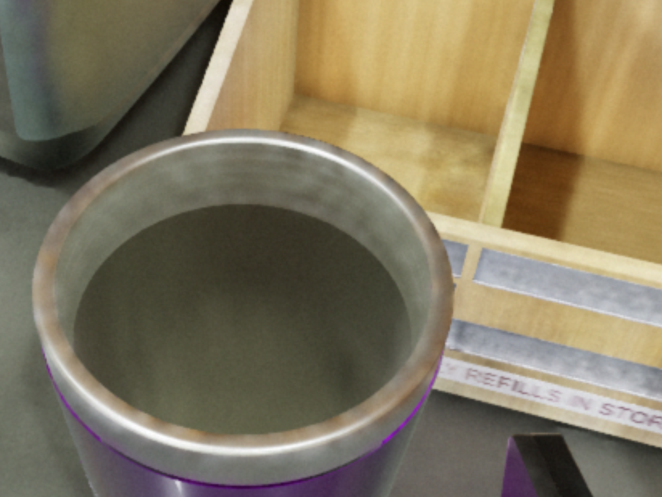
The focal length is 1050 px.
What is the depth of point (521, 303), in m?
0.323
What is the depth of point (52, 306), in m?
0.202
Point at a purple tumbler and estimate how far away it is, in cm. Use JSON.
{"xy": [224, 478], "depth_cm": 19.0}
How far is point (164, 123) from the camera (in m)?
0.464
